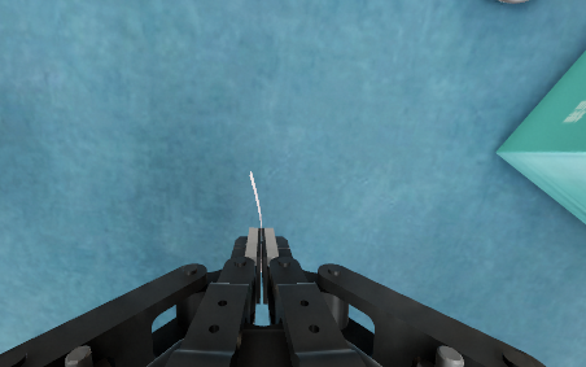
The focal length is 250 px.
I want to know how far the spot at x=436, y=327 is from the spot at x=157, y=284. (in inches)
=> ~3.3 in
Please estimate how far the spot at x=192, y=296 lies from the spot at x=112, y=322. (in inches)
=> ~1.0 in
Range to the spot at x=205, y=350? (in inches)
=> ~2.0 in
If I'm looking through this camera, how far away is the spot at x=481, y=339? (in inches)
=> ~2.8 in
Tell me the distance from the viewpoint to the spot at x=192, y=296. (in inches)
=> ~3.3 in
